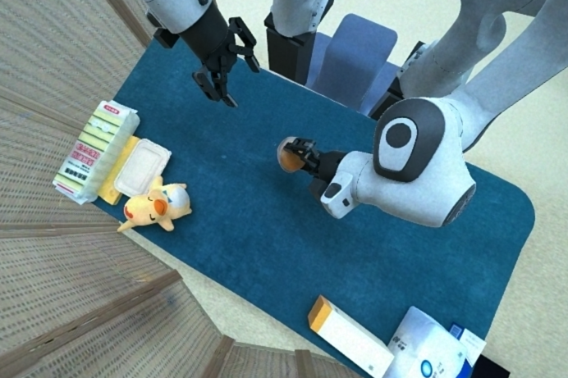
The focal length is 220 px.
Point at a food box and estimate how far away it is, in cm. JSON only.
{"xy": [134, 184], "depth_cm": 69.8}
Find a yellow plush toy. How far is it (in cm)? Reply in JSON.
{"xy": [171, 201], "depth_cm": 61.7}
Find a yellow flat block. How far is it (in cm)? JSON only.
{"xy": [107, 184], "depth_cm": 71.8}
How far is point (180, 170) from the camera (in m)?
0.728
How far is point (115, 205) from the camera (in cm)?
72.2
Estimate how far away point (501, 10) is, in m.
0.414
